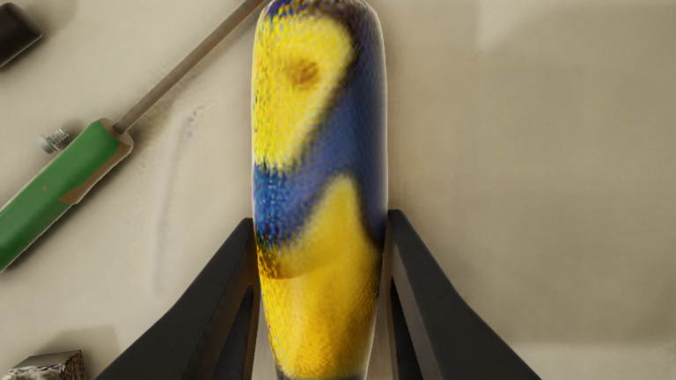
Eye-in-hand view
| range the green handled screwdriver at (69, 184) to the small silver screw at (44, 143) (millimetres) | 14 |
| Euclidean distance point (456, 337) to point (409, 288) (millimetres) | 14 |
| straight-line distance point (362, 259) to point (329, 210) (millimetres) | 13 |
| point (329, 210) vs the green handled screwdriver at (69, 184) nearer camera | point (329, 210) |
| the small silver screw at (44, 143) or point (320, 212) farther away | small silver screw at (44, 143) |
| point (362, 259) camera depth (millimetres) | 88 |
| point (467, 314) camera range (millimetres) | 65 |
